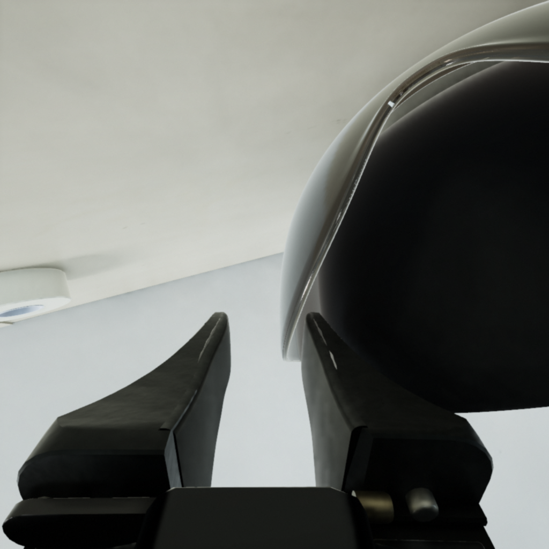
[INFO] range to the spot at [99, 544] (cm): 5.0
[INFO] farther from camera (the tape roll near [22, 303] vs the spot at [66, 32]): tape roll near [22, 303]
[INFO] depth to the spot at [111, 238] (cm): 24.9
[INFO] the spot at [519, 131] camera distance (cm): 10.1
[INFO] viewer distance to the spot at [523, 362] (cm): 8.3
